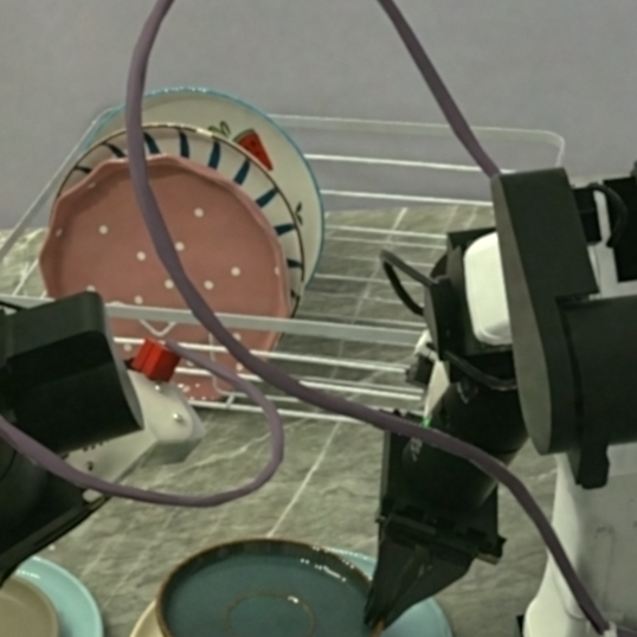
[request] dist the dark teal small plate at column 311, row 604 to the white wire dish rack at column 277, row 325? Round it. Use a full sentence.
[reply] The estimated distance from the white wire dish rack at column 277, row 325 to the dark teal small plate at column 311, row 604 is 0.2 m.
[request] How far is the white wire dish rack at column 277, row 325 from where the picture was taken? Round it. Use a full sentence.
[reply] The white wire dish rack at column 277, row 325 sits 1.3 m from the camera.
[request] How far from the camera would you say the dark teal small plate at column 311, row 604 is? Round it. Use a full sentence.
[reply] The camera's distance to the dark teal small plate at column 311, row 604 comes out to 1.2 m.
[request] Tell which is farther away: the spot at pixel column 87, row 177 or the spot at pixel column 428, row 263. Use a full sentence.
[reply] Out of the spot at pixel column 87, row 177 and the spot at pixel column 428, row 263, the one further from the camera is the spot at pixel column 428, row 263.
